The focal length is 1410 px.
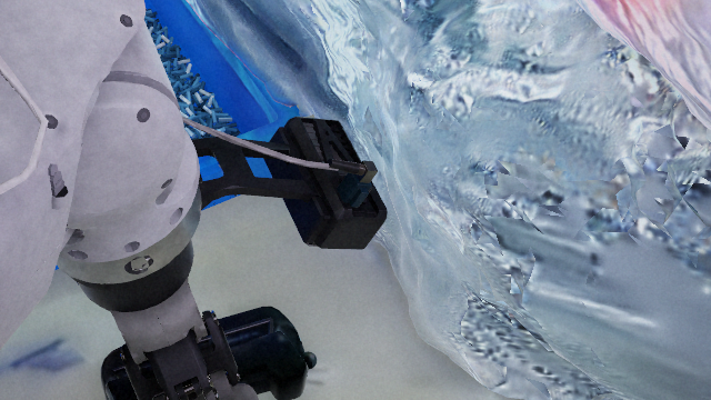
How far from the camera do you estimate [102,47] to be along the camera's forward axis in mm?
501

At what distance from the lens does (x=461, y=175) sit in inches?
26.34

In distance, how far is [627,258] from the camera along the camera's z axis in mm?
671

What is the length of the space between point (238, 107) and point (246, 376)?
0.20 meters

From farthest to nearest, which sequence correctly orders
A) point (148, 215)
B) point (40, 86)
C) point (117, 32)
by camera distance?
1. point (148, 215)
2. point (117, 32)
3. point (40, 86)

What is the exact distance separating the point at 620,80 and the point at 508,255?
9.8 centimetres

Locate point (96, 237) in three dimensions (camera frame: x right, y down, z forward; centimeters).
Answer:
(-10.5, 1.5, 57.4)

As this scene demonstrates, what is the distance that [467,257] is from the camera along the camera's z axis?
697 millimetres

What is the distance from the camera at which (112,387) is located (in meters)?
0.74

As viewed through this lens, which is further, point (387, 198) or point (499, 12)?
point (387, 198)

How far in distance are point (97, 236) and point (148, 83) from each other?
3.04 inches

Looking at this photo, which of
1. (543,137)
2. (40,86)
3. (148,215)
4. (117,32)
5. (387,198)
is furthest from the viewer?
(387,198)

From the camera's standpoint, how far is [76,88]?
1.592 feet

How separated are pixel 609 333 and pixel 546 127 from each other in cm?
11.3

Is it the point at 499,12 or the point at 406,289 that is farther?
the point at 406,289

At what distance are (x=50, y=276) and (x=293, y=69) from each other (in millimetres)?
327

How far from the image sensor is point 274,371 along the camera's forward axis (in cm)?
75.9

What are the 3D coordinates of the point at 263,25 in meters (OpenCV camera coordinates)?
(-0.052, -0.100, 0.805)

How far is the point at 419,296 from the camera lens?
2.560 feet

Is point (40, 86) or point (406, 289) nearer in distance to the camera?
point (40, 86)

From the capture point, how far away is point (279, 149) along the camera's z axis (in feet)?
2.25

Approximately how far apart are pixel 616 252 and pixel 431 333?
0.15 meters

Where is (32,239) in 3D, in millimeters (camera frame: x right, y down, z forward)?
(-107, 13, 467)
